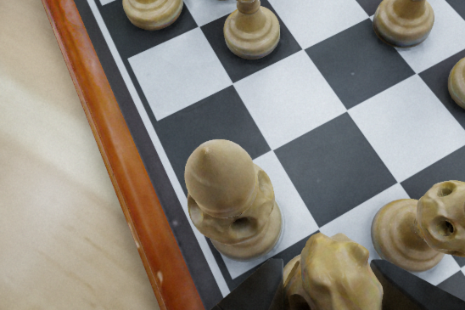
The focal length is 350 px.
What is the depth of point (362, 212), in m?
0.148
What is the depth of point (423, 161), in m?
0.155
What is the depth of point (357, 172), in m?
0.154
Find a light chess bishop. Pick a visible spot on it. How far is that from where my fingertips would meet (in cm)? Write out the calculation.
Where the fingertips would meet: pixel (319, 277), depth ~ 10.4 cm
Light chess bishop: pixel (232, 201), depth ~ 7.6 cm
Forward = object depth - fingertip depth = 7.6 - 10.4 = -2.8 cm
Right of the fingertips ~ -2.3 cm
Down from the fingertips ~ -2.7 cm
Distance = sqrt(forward**2 + right**2 + down**2) = sqrt((-2.8)**2 + (-2.3)**2 + (-2.7)**2) = 4.5 cm
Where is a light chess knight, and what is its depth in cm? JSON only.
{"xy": [322, 274], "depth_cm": 5.6}
